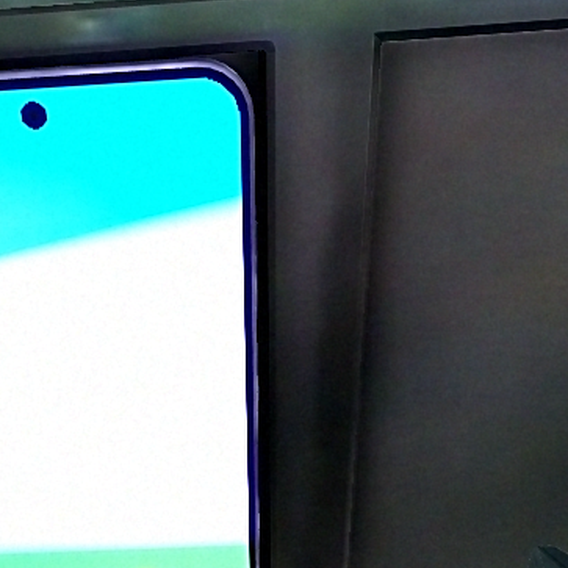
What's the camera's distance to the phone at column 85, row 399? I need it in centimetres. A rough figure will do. 14 centimetres
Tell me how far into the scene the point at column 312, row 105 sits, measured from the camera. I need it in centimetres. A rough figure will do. 13 centimetres
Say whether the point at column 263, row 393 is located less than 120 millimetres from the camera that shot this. No
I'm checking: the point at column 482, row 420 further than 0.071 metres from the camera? Yes
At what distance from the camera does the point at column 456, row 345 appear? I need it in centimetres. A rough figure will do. 16 centimetres
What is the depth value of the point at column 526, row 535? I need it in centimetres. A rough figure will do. 18 centimetres
